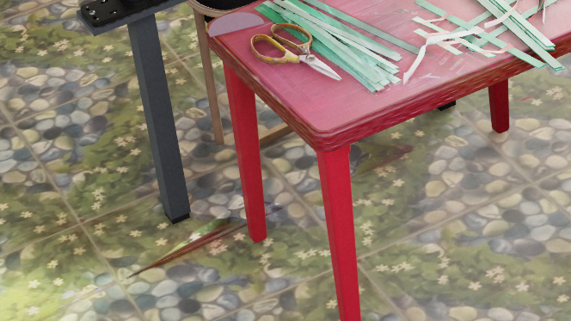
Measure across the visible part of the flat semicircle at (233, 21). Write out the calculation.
True span ≈ 9.0 cm
Edges: (209, 28), (257, 16)
Span in the image = √((257 − 209)² + (28 − 16)²) = 49 px
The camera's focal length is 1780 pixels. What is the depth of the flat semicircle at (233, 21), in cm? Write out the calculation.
Depth = focal length × true span / span in the image = 1780 × 9.0 / 49 = 326.9 cm
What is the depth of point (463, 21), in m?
3.066
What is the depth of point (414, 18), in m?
3.071
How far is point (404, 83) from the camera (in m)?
2.943
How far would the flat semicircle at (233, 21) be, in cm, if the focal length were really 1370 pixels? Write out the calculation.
Depth = focal length × true span / span in the image = 1370 × 9.0 / 49 = 251.6 cm
